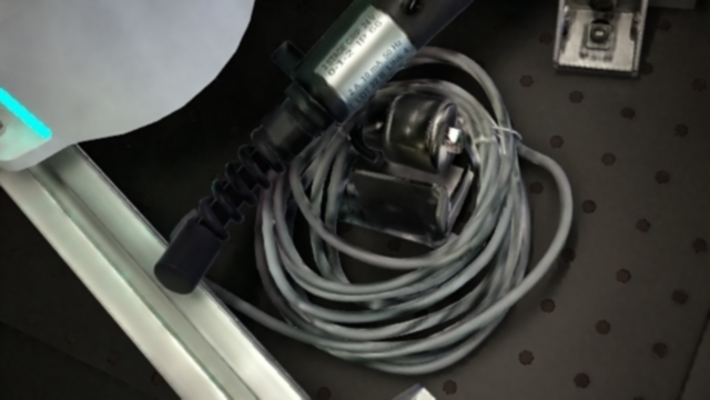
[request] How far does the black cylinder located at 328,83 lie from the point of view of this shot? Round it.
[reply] ~43 cm.
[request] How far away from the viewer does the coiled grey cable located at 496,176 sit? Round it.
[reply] ~43 cm.
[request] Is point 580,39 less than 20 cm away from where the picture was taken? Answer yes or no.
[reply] No.
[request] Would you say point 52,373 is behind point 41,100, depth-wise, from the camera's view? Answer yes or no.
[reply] Yes.
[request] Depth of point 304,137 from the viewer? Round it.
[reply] ~43 cm.
